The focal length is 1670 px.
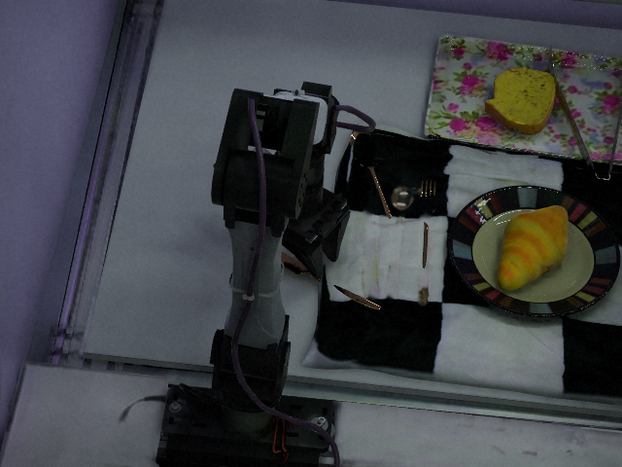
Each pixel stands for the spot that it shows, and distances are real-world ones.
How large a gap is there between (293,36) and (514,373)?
0.676 m

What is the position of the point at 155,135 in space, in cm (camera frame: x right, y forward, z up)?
(-21.7, 233.5, 13.6)

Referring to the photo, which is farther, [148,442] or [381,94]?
[381,94]

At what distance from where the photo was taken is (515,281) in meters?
2.144

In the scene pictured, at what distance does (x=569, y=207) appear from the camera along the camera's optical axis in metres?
2.245

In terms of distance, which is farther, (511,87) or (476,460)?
(511,87)

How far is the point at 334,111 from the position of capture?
1971mm

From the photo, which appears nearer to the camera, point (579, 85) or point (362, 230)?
point (362, 230)

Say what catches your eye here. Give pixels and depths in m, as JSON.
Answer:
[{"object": "yellow croissant", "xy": [543, 228], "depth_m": 2.165}, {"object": "yellow bread slice", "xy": [517, 103], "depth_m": 2.360}]

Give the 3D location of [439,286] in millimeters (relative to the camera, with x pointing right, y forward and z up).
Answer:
(167, 2167, -69)

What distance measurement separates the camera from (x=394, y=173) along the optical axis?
7.526ft

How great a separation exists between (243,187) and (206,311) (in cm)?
44.0

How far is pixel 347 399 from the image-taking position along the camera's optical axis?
207.9 cm

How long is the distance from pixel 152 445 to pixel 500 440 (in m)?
0.418

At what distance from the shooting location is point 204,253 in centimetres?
219.9

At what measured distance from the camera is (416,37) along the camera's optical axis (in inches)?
97.96

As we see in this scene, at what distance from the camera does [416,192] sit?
7.458ft

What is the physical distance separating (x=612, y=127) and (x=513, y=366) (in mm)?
465
